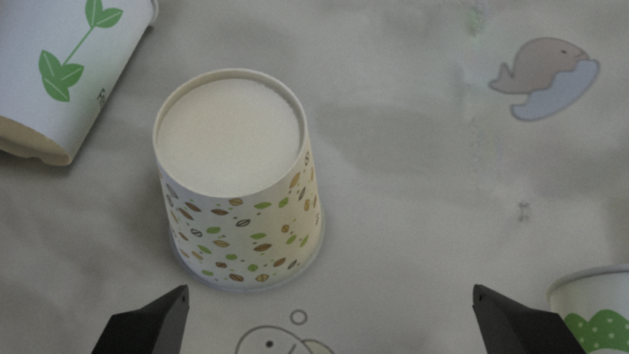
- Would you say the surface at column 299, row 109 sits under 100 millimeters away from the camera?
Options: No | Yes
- No
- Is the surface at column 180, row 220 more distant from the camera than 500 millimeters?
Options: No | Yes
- No
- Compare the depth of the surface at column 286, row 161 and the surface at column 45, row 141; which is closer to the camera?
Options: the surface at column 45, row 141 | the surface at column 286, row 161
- the surface at column 286, row 161
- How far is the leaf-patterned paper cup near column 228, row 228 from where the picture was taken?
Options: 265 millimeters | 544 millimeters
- 265 millimeters
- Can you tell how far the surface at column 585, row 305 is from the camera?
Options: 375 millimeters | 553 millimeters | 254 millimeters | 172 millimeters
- 254 millimeters
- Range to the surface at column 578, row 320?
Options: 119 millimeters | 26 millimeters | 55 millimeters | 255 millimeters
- 255 millimeters
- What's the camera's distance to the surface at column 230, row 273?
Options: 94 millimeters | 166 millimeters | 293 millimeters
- 293 millimeters
